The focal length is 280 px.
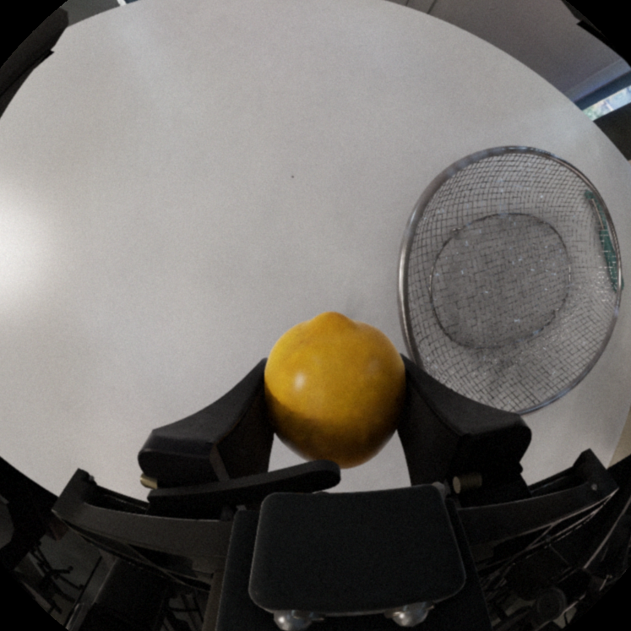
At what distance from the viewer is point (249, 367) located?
21.1 centimetres

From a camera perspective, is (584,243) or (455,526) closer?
(455,526)

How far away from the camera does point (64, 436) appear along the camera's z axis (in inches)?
7.81

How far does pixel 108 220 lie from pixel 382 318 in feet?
0.842

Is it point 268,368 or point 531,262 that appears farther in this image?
point 531,262

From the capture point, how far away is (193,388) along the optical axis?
20.8 centimetres

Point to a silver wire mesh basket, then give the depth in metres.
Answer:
[412,345], 0.149 metres

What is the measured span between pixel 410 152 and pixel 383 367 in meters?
0.214

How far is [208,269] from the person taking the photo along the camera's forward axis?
0.665ft

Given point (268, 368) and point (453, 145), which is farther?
point (453, 145)

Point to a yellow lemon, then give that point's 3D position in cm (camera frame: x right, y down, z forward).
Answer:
[327,402], at (0.4, 2.6, 8.1)

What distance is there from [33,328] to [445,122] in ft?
1.583

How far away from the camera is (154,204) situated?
0.636 ft

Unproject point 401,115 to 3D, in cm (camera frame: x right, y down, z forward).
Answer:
(8.1, -19.0, 20.6)

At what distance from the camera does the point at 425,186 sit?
0.698ft

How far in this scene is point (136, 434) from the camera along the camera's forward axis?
0.677 ft

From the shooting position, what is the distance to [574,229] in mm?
234

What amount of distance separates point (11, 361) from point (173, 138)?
324mm

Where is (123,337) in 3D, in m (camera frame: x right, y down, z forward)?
(-0.166, 0.019, 0.200)
